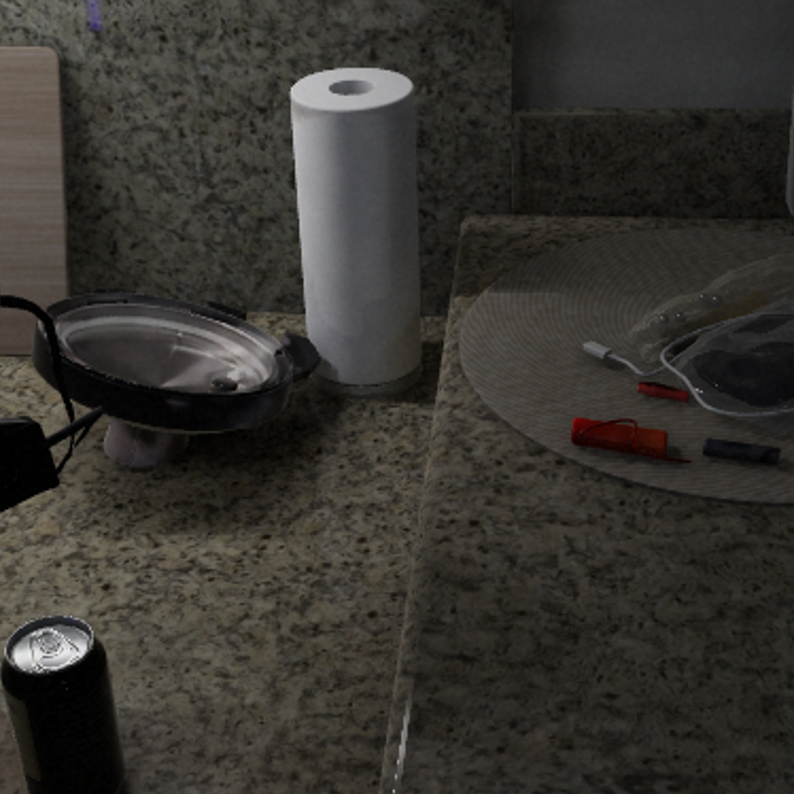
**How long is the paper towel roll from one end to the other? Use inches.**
11.3

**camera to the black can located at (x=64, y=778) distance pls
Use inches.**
37.2

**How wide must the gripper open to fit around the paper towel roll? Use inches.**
4.2

